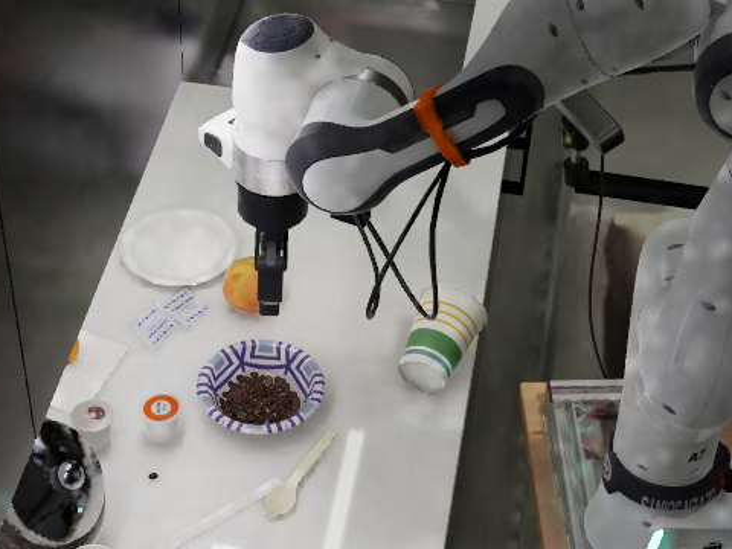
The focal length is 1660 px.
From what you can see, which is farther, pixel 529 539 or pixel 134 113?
pixel 529 539

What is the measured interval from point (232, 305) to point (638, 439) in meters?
0.57

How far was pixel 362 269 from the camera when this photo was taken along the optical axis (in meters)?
2.17

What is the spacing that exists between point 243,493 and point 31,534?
0.995 ft

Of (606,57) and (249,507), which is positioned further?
(249,507)

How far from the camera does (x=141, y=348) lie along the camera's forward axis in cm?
205.0

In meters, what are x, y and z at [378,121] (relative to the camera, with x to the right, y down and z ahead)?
(0.012, -0.141, 1.531)

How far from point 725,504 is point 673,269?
1.017ft

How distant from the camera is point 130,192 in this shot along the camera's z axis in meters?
1.33

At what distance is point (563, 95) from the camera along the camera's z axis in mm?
1510

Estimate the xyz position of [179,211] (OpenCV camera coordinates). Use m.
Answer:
(-0.249, -0.084, 2.214)

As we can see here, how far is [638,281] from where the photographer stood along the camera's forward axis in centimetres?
172.2

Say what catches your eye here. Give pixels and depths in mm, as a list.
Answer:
- hand wipe packet [154, 325]: 2076 mm
- paper cup [427, 351]: 1976 mm
- white plate [171, 246]: 2185 mm
- patterned bowl [278, 372]: 2019 mm
- creamer cup [92, 414]: 1907 mm

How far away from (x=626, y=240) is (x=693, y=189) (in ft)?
4.71

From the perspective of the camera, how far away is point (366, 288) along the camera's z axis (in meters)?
2.14

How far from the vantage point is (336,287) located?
2141 millimetres

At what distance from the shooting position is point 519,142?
2844mm

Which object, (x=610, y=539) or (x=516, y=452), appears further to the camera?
(x=516, y=452)
